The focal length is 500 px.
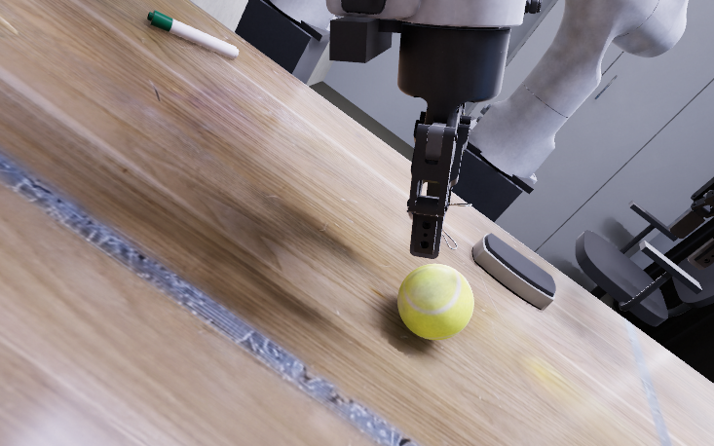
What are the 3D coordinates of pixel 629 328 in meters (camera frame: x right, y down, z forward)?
(0.400, 0.155, 0.731)

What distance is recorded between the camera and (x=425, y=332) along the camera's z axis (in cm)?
41.6

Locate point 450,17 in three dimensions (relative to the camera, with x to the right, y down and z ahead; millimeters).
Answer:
(57, -126, 306)

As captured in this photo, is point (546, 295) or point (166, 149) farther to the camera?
point (546, 295)

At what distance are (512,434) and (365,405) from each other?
5.80 inches

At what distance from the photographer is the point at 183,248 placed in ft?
1.21

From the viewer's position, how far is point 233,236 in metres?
0.41

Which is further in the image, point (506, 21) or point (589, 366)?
point (589, 366)

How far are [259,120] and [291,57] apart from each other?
440 mm

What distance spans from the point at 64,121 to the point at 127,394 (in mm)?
247

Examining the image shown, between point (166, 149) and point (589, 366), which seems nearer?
point (166, 149)

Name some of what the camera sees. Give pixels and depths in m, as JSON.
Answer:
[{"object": "yellow tennis ball", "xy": [438, 306], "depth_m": 0.404}, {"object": "green marker pen", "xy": [190, 33], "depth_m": 0.626}, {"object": "whiteboard eraser", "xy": [535, 287], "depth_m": 0.601}]

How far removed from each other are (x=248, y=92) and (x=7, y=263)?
39.2cm

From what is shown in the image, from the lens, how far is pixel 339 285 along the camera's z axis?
1.434ft

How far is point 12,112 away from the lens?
0.38 metres

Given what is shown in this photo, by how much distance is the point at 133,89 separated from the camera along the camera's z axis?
48.9cm

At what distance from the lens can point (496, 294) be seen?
58.4cm

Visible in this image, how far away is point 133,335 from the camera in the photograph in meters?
0.30
